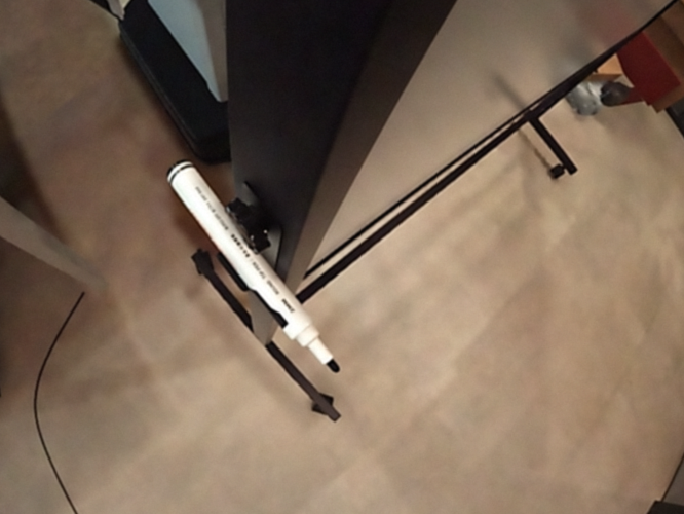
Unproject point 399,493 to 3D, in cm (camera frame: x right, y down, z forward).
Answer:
(15.3, 65.6, 95.9)

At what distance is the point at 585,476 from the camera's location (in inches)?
43.22

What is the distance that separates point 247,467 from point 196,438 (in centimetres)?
14.7

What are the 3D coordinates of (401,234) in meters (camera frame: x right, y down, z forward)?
(0.172, -0.065, 1.153)

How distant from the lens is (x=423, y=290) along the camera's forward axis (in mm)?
1126

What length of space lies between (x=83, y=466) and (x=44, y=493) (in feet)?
0.569

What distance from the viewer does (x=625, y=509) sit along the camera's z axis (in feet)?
3.616

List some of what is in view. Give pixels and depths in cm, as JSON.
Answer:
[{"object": "long black panel", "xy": [327, 12], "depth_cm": 5.2}, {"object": "whiteboard pen", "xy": [279, 301], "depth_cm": 18.6}]

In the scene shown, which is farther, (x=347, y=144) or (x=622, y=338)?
(x=622, y=338)

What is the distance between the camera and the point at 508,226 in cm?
125.7

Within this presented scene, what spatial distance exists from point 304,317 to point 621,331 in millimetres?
1595

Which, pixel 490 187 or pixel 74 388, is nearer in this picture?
pixel 74 388

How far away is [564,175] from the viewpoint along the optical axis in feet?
4.576

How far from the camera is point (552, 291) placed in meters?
1.239

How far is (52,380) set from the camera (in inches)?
32.52

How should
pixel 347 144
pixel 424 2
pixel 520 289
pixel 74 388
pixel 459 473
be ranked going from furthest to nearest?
pixel 520 289 > pixel 459 473 > pixel 74 388 > pixel 347 144 > pixel 424 2

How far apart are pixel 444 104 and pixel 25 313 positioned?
45.82 inches

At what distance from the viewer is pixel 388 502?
94.7 cm
